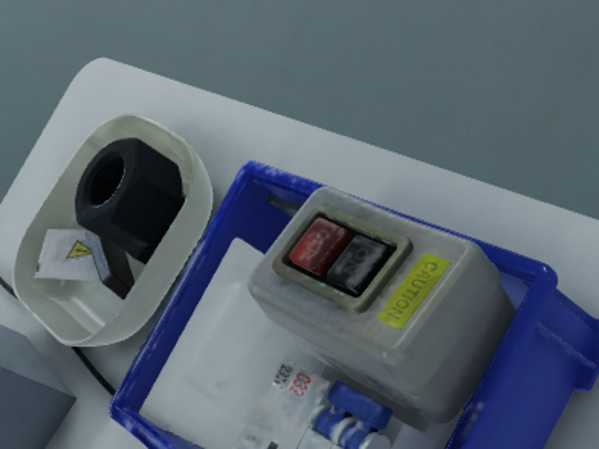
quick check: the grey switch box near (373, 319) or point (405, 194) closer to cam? the grey switch box near (373, 319)
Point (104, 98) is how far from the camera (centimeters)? around 76.6 cm
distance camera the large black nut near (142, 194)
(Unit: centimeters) around 58.3 cm
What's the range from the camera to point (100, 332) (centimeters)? around 58.6 cm
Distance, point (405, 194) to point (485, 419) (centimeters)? around 17.7 cm
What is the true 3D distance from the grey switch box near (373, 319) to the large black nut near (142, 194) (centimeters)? around 24.0 cm
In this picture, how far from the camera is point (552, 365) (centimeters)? around 40.7 cm
